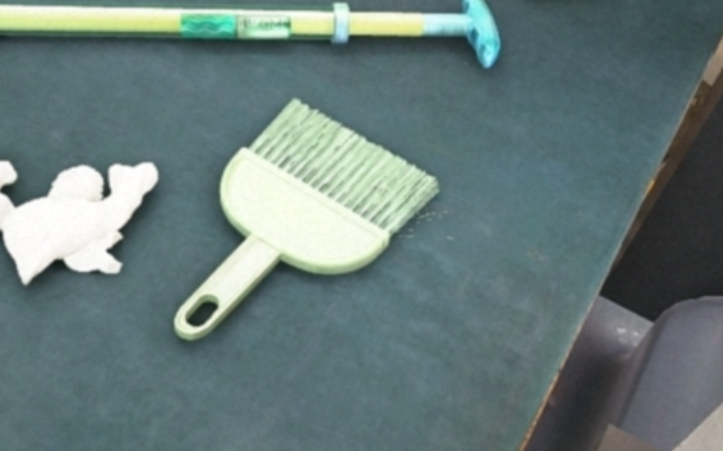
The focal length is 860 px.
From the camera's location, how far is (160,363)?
1.656ft

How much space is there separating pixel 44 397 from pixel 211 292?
10.8 cm

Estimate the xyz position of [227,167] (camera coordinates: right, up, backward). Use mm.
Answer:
(-89, 38, -572)

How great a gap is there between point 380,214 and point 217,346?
135 mm

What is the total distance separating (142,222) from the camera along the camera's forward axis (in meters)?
0.56

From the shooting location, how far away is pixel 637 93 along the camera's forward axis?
675 mm

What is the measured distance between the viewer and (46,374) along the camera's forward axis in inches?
19.47

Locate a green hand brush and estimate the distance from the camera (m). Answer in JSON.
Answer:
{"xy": [322, 208], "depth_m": 0.560}

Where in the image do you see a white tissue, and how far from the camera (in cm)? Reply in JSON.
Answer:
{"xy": [35, 230], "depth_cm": 52.1}

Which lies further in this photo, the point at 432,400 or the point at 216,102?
the point at 216,102

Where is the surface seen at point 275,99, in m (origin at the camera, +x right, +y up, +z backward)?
(-0.063, 0.092, -0.633)

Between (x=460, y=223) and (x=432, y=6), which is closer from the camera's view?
(x=460, y=223)

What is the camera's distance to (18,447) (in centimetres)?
46.9

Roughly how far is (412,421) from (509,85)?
0.29 meters

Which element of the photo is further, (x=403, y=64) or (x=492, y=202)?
(x=403, y=64)

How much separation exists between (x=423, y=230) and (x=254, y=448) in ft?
0.61

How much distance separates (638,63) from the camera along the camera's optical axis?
0.69 metres

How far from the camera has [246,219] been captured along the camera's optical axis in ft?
1.81

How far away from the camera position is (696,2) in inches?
29.46
